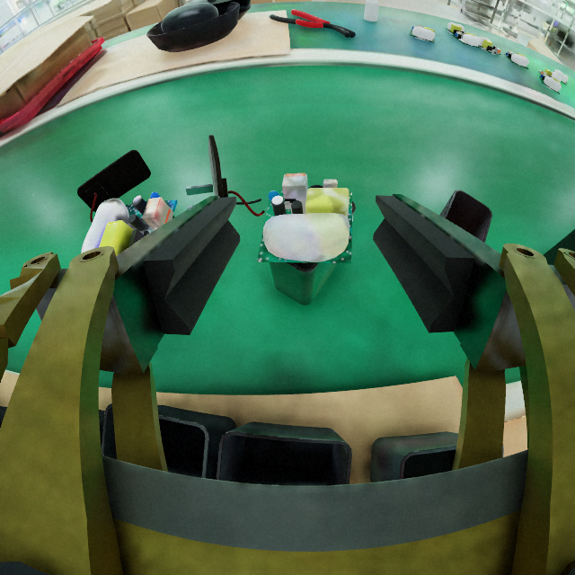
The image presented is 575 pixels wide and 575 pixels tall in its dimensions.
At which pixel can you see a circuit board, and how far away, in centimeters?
[296, 232], 12.7 centimeters

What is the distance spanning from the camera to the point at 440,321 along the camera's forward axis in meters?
0.06

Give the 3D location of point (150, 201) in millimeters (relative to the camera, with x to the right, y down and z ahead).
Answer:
(-74, -46, 142)

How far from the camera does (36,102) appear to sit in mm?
320

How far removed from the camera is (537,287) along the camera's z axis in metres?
0.03

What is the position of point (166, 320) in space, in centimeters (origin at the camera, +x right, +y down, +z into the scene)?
(-2.9, 0.8, 6.7)

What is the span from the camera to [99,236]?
0.450 ft

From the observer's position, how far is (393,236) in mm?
103

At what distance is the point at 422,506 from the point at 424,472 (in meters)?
0.17

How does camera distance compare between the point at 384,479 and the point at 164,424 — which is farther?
the point at 164,424

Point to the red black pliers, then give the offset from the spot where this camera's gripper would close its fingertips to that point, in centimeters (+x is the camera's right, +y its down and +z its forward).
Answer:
(312, 22), offset (3.3, -40.8, 22.1)

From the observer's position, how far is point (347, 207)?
13.1 cm

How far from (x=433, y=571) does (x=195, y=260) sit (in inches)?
3.39

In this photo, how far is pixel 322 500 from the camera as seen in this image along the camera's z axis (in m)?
0.02

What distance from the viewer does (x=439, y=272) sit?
64 millimetres

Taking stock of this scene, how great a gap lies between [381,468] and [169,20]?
58.7 cm

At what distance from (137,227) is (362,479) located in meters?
0.19

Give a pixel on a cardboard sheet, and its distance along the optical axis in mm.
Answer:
(101, 70), 365 mm

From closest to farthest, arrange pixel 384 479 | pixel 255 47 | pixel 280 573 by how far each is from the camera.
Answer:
pixel 280 573 < pixel 384 479 < pixel 255 47

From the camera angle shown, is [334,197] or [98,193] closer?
[334,197]
